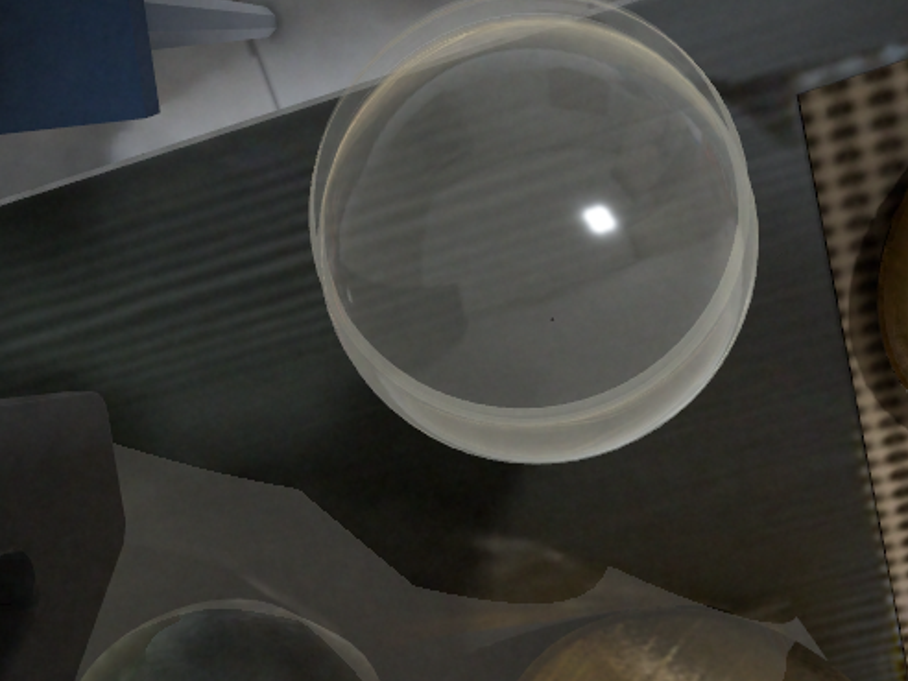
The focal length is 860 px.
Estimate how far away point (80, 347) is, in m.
0.15
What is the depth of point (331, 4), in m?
0.78
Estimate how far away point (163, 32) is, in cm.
51.1
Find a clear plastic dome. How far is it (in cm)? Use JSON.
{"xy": [440, 288], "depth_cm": 9.7}
